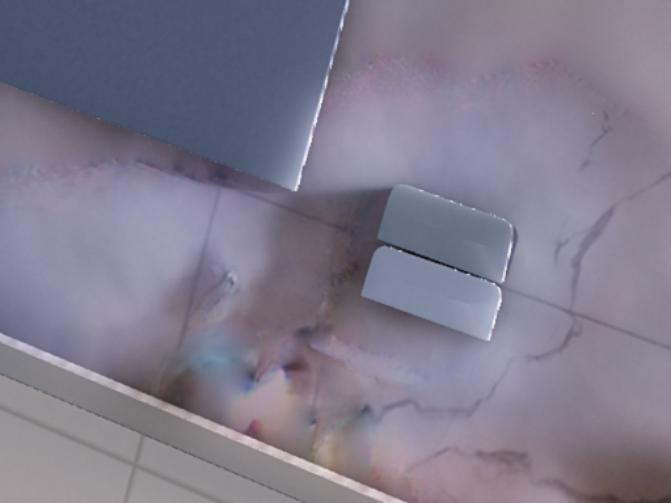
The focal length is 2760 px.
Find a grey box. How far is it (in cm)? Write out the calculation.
Location: (460, 229)
Edge pixels: (385, 209), (509, 254)
Apparent size = √((509 - 385)² + (254 - 209)²) = 132 px
True size ≈ 17.1 cm
Depth = focal length × true size / apparent size = 2760 × 17.1 / 132 = 357.5 cm
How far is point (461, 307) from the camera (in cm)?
340.7
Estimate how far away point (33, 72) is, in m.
3.663
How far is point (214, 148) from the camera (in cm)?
354.9
